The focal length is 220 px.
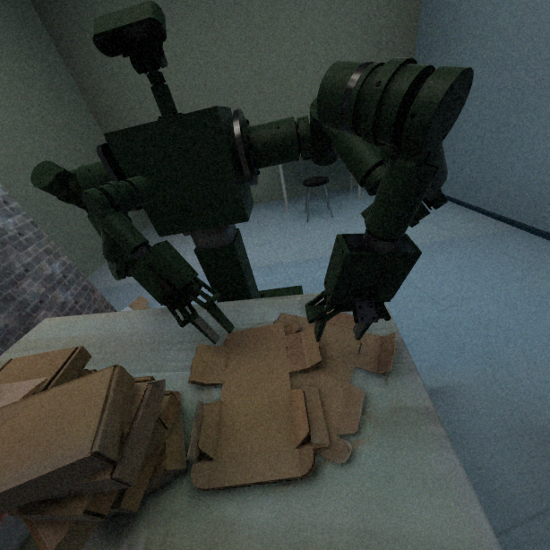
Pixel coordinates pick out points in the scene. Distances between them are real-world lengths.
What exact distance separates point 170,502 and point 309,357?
0.326 m

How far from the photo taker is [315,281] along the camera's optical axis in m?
1.872

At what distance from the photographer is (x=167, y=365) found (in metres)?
0.558

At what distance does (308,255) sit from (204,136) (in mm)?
1761

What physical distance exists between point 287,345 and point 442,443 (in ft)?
1.019

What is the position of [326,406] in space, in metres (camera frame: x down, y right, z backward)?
(0.247, 0.097, -0.412)

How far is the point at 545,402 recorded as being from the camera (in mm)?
936

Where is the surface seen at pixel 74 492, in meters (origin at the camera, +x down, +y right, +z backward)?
(0.240, -0.221, -0.243)

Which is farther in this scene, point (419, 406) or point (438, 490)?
point (419, 406)

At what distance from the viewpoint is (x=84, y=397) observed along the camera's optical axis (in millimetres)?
257

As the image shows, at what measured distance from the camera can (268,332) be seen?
21.95 inches

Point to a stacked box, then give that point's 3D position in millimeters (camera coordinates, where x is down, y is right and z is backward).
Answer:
(22, 448), at (176, -256, -224)

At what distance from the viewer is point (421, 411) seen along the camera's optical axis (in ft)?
1.243

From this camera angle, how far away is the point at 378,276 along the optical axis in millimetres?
280

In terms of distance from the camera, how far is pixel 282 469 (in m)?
0.337

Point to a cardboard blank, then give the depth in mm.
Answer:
(319, 433), 366 mm

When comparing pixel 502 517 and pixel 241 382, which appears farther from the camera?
pixel 502 517

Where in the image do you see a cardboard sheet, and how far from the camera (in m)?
(252, 399), 0.438 m

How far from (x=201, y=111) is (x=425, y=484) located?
804 mm

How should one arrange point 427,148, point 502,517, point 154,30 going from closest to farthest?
point 427,148 < point 154,30 < point 502,517
